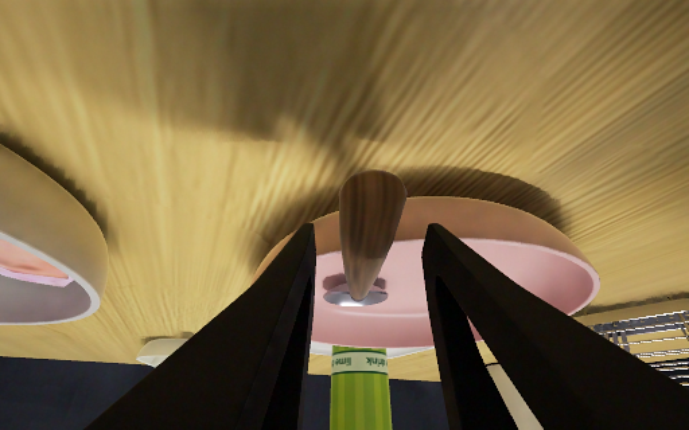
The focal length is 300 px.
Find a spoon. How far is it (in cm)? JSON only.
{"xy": [373, 217], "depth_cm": 6.6}
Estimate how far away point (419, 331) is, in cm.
27.5
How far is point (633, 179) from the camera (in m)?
0.13
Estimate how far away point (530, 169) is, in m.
0.13
